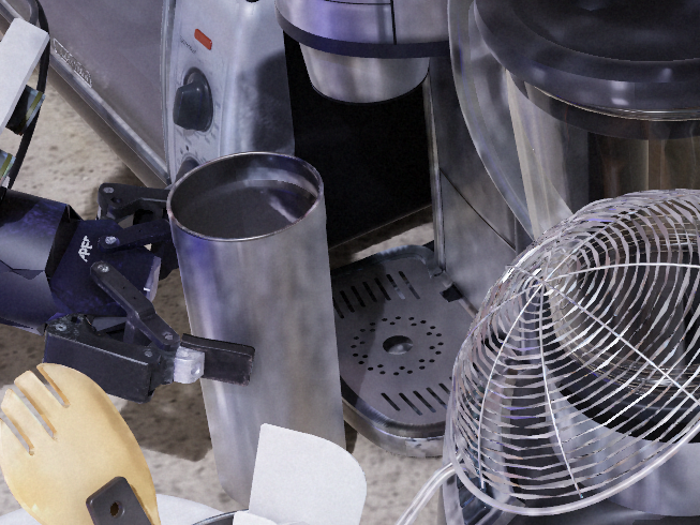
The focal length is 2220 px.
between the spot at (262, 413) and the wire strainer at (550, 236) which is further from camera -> spot at (262, 413)
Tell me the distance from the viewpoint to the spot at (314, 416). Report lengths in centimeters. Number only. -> 118.4
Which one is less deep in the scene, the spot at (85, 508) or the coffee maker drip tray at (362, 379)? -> spot at (85, 508)
